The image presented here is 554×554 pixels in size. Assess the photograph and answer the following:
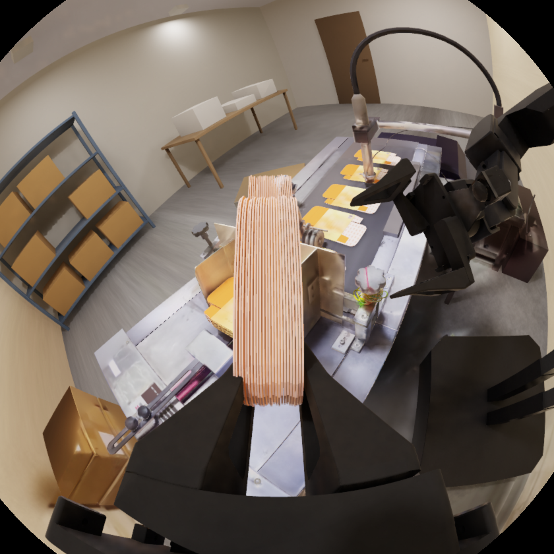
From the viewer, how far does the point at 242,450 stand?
0.256 ft

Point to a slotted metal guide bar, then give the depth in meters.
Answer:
(144, 421), 0.307 meters

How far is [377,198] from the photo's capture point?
0.795 feet

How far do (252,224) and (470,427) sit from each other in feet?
3.363

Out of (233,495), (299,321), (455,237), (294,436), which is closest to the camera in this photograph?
(233,495)

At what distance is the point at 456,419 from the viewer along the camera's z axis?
583 millimetres

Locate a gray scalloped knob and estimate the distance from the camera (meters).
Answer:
(372,283), 0.320 meters

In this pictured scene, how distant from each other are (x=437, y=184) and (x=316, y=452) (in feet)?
0.857

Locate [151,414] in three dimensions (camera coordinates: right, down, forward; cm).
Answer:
(-21.2, 23.5, 31.7)

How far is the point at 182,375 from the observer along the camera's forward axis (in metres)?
0.374

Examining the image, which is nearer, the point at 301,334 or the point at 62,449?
the point at 301,334

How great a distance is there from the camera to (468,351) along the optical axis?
71.4cm

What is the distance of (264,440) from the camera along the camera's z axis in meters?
0.304

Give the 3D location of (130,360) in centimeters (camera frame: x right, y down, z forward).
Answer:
(-32.4, 18.5, 43.4)

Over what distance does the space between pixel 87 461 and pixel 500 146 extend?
1555 mm

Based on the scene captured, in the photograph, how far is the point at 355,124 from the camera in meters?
0.567

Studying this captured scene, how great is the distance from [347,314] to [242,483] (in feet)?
1.453

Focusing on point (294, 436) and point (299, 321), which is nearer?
point (299, 321)

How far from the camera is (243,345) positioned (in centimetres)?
7.7
